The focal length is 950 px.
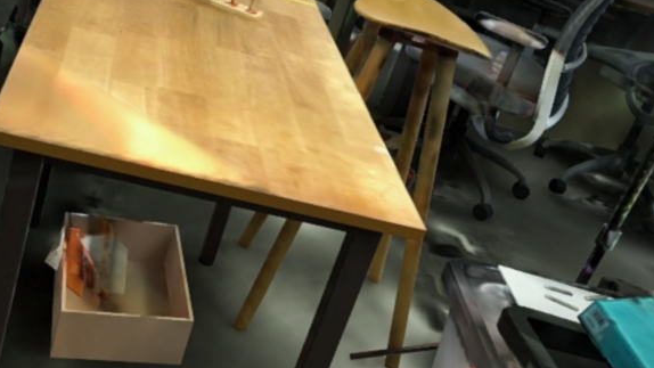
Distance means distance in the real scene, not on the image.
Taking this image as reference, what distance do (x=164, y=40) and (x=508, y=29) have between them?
172.6 cm

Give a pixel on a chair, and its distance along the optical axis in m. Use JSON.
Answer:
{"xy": [520, 80], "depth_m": 3.511}

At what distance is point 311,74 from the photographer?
1.775m

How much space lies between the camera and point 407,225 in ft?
4.298

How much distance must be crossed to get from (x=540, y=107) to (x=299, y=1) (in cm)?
130.1

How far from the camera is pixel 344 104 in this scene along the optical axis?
1.682 metres

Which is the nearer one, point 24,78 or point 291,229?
point 24,78

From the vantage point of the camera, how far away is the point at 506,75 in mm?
3220

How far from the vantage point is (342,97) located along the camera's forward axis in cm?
171.2

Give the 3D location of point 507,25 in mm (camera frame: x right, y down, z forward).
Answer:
(583, -515, 3160)

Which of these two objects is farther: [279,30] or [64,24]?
[279,30]

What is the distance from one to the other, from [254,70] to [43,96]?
19.01 inches

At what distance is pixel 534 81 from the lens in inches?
139.73

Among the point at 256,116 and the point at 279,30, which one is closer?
the point at 256,116

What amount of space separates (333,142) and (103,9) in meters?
0.548

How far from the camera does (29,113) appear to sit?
4.051ft

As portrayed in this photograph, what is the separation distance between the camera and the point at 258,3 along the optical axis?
6.942 ft

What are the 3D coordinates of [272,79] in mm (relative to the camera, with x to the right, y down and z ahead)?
(-95, -185, 1681)

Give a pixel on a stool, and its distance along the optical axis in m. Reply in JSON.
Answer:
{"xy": [393, 1], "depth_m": 2.383}
